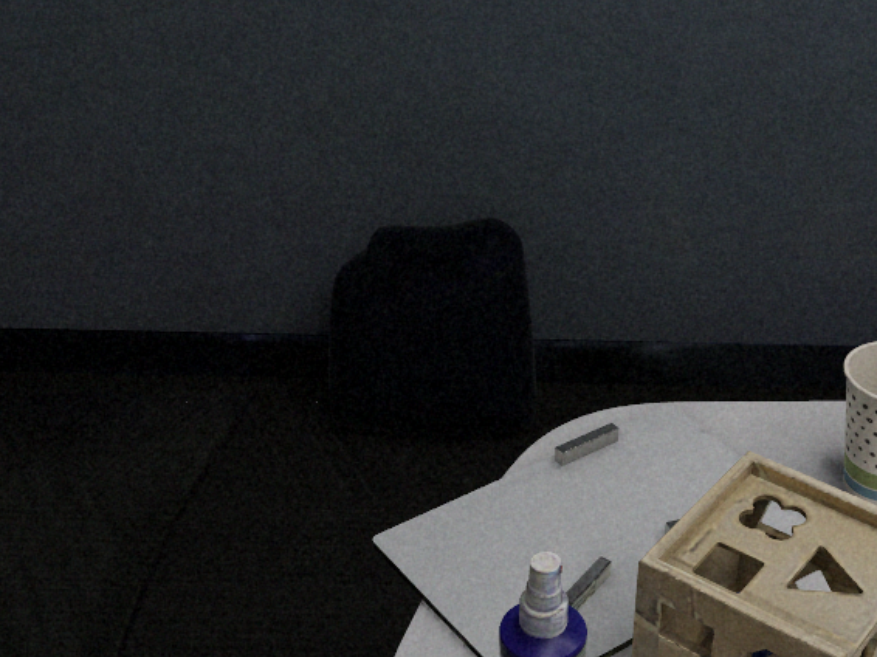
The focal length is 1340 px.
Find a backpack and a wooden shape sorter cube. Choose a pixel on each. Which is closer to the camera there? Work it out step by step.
Backpack: pixel (460, 302), depth ≈ 217.5 cm
Wooden shape sorter cube: pixel (684, 626), depth ≈ 91.4 cm
Depths: 91.4 < 217.5
Closer: wooden shape sorter cube
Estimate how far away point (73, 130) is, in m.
2.227
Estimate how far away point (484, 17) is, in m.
2.124
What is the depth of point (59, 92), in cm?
218.5
